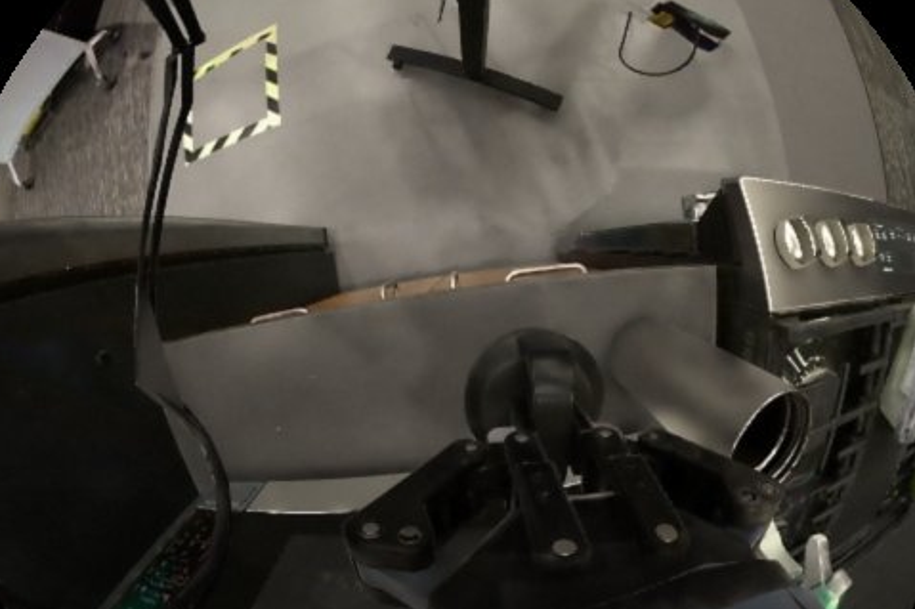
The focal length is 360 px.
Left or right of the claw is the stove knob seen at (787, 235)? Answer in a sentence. Relative to the end effector, the stove knob seen at (787, 235) falls on the right.
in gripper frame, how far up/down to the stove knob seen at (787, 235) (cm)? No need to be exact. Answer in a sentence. The up/down move of the end effector in its own frame that lines it up with the stove knob seen at (787, 235) is 12 cm up.
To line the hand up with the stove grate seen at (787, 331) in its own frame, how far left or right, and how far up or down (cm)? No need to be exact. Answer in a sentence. To center the stove grate seen at (787, 331) on the tool axis, the gripper moves 25 cm right and 3 cm up.
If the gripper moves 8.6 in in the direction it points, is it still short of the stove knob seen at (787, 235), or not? no
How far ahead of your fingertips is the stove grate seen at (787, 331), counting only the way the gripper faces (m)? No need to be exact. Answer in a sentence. The forward offset of the stove grate seen at (787, 331) from the gripper's fingertips along the gripper's pointing direction is 0.08 m.
